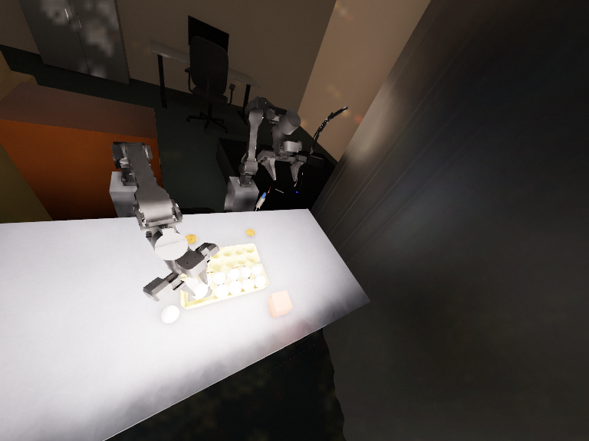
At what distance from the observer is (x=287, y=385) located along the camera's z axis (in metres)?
1.103

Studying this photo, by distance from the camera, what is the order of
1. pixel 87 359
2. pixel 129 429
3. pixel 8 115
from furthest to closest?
pixel 129 429
pixel 8 115
pixel 87 359

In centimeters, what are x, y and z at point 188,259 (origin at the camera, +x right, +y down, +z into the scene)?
(-25.3, 9.4, 44.1)

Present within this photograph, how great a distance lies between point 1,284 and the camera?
44.9 cm

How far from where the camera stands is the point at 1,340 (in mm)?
391

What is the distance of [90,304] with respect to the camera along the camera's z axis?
0.481m

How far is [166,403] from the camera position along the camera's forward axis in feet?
1.350

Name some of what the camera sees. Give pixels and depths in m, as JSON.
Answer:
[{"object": "orange cube", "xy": [281, 299], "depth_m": 0.615}]

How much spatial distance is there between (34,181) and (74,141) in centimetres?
28.9

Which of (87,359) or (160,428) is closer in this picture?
(87,359)

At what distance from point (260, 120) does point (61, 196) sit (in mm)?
1077

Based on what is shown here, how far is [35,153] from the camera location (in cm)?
78.4

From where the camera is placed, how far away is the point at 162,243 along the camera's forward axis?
0.363 m

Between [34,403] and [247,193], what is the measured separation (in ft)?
2.950

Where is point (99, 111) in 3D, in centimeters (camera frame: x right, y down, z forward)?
(-98.2, -55.0, 92.9)

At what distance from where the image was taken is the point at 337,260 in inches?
36.22

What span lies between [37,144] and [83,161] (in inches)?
5.18

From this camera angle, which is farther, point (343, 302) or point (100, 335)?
point (343, 302)
